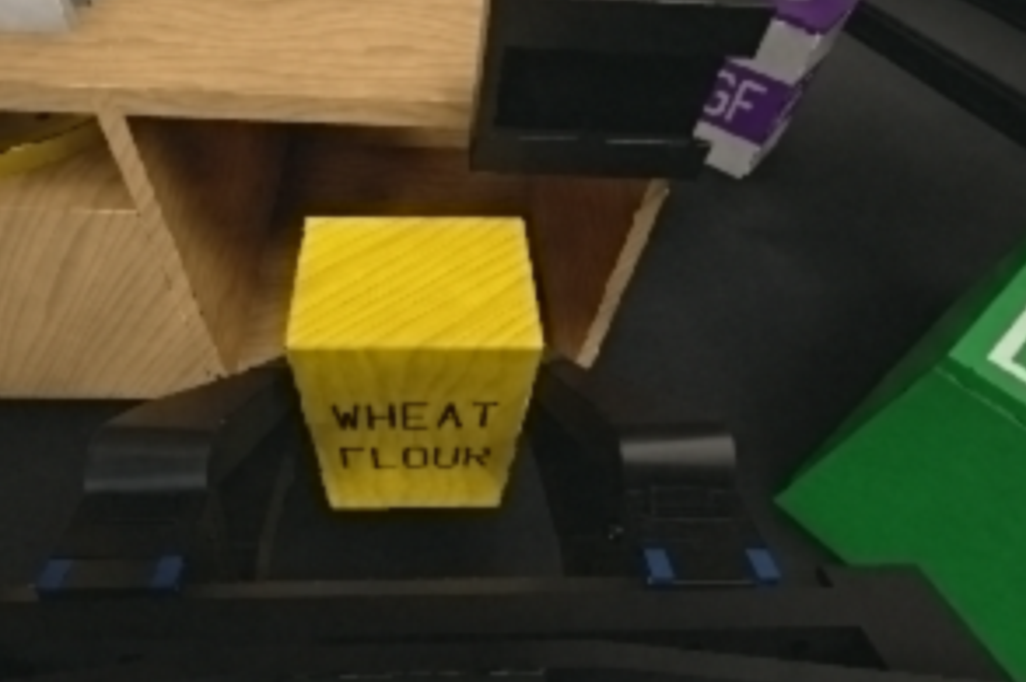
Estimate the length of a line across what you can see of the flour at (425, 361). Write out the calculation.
Actual span ≈ 4.9 cm
Opposite edges: (291, 361), (538, 361)
Span in pixels = 538 - 291 = 247 px
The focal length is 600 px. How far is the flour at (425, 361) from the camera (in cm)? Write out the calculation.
Depth = focal length × actual span / span in pixels = 600 × 4.9 / 247 = 11.9 cm
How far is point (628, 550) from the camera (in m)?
0.095
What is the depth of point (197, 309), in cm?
19.0
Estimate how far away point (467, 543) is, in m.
0.204
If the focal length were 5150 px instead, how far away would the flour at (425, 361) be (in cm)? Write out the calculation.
Depth = focal length × actual span / span in pixels = 5150 × 4.9 / 247 = 102.2 cm
